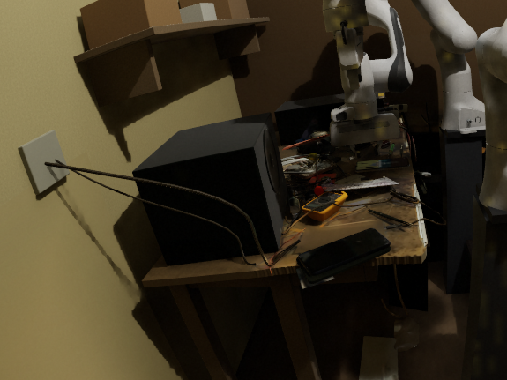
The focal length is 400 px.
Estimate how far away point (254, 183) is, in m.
0.79
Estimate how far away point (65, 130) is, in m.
0.75
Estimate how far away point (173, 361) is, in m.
1.08
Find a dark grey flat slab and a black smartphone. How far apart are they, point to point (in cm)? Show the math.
Dark grey flat slab: at (304, 276), depth ~ 76.8 cm
Black smartphone: at (313, 262), depth ~ 77.7 cm
Gap in the image plane ~ 3.1 cm
Depth gap = 77.7 - 76.8 = 0.9 cm
Straight-line distance = sqrt(gap in the image plane**2 + depth gap**2) = sqrt(3.1**2 + 0.9**2) = 3.2 cm
